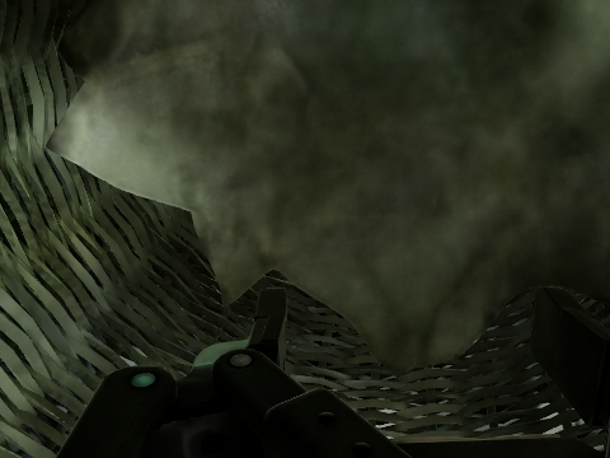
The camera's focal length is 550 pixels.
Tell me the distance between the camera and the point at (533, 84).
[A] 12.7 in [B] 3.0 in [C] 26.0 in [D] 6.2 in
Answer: [D] 6.2 in
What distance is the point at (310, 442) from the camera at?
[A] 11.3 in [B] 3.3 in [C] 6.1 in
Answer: [B] 3.3 in
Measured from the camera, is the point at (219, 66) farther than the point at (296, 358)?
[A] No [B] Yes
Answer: [A] No
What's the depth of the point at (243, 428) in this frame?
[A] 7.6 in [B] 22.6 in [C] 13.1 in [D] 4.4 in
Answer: [D] 4.4 in
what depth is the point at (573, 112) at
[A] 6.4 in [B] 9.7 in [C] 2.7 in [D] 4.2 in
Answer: [A] 6.4 in
